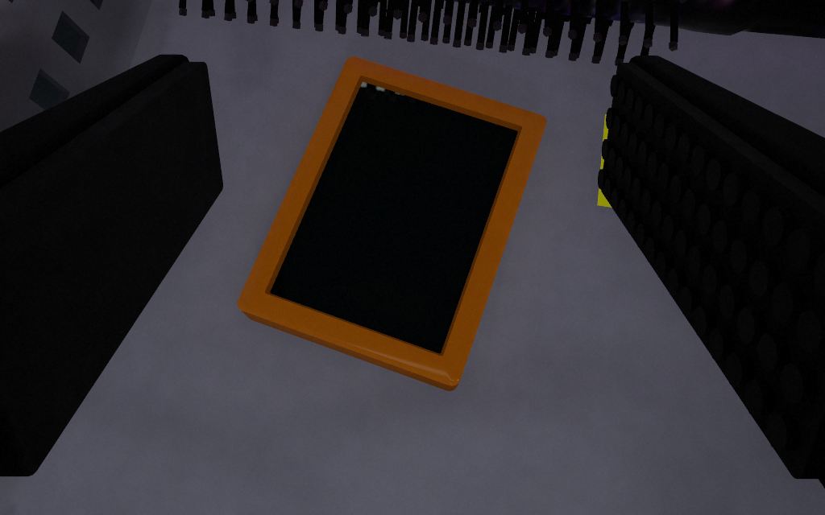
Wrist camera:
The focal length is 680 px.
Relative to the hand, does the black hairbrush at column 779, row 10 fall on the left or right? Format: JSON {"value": "right"}
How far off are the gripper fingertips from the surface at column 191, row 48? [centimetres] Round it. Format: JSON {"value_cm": 6}
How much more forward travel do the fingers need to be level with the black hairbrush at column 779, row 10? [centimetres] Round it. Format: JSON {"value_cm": 2}
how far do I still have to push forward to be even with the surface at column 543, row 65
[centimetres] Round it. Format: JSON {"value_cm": 3}
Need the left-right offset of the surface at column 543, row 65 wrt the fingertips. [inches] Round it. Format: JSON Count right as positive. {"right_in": 1}
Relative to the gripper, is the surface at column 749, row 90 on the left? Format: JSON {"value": false}
